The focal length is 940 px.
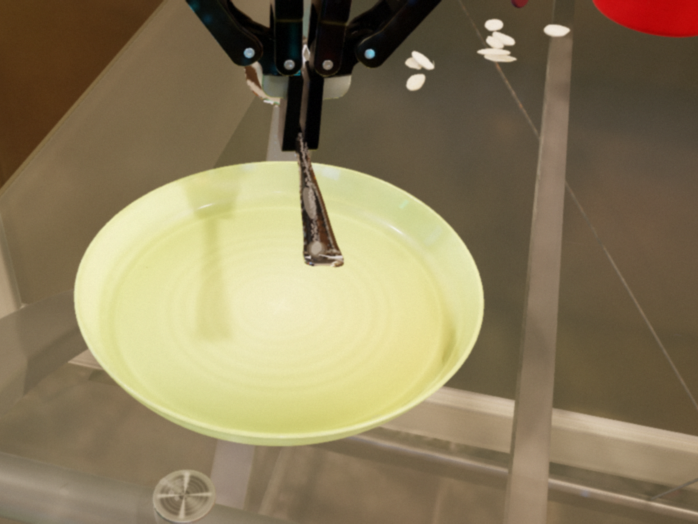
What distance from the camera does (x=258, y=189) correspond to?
502mm

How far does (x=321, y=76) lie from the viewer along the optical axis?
416mm

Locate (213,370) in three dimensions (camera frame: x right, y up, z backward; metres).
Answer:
(-0.059, -0.048, -0.411)

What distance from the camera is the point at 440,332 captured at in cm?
43.6

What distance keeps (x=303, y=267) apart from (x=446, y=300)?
0.073 metres

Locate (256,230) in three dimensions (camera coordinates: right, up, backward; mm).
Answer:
(-48, 16, -485)

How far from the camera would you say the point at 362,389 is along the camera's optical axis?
1.337 feet

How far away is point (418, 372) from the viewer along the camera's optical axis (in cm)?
41.7

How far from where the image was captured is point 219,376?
1.339 ft

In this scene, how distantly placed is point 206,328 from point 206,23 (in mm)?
136

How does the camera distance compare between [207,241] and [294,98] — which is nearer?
[294,98]

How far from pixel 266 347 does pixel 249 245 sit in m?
0.072

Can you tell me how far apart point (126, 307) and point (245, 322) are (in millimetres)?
57

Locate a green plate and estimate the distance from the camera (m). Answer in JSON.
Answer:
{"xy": [278, 331], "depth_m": 0.431}

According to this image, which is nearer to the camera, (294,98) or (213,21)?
(213,21)

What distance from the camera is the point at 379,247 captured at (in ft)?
1.577

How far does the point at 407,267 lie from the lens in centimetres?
47.0

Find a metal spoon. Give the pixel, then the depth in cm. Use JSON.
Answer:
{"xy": [317, 221], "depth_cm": 38.0}

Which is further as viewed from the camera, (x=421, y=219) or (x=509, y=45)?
(x=509, y=45)
